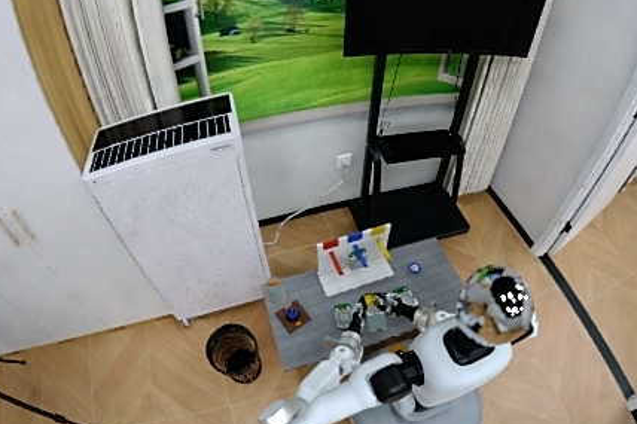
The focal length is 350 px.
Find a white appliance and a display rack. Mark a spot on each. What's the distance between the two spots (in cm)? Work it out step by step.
White appliance: pixel (191, 232), depth ≈ 124.1 cm
Display rack: pixel (335, 253), depth ≈ 155.7 cm
Offset across the image ≈ 54.5 cm
Depth offset = 155.7 - 124.1 = 31.6 cm
Distance = √(offset across the image² + depth offset²) = √(54.5² + 31.6²) = 63.0 cm
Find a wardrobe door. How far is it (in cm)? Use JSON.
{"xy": [18, 332], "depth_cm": 123.9}
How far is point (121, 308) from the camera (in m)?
1.462
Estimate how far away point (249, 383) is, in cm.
155.1
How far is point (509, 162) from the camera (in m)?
2.226
